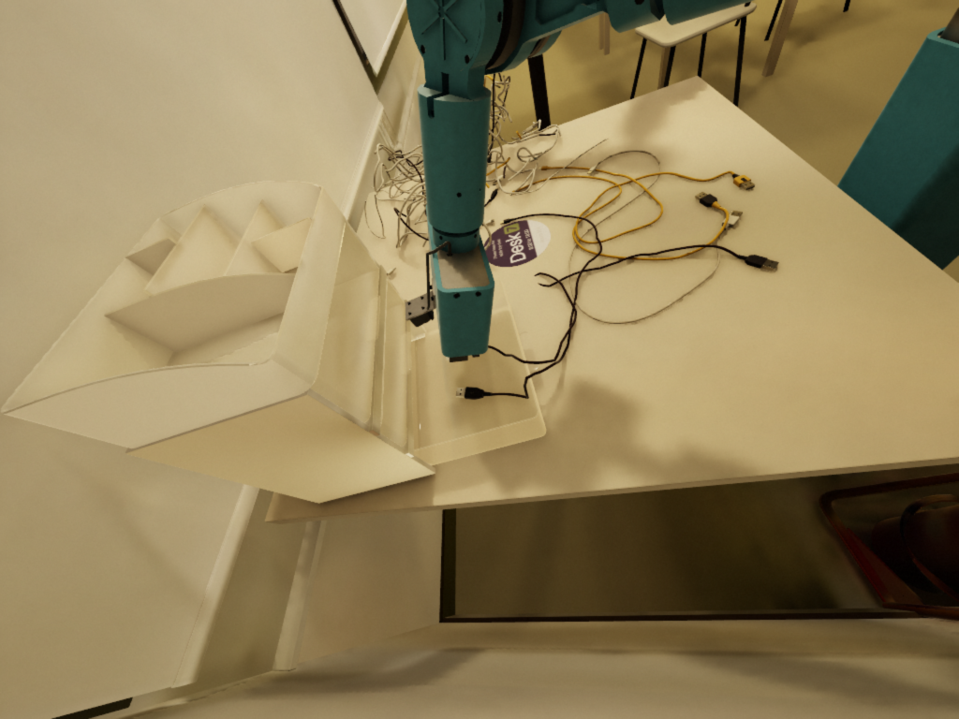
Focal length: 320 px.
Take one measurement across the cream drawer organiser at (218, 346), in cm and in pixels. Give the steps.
True size ≈ 29.5 cm
Opposite edges: (256, 486), (330, 197)
Size in pixels = sqrt((330 - 256)^2 + (486 - 197)^2) = 298 px
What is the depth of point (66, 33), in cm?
33.0
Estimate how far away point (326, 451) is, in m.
0.293
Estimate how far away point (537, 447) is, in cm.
36.5
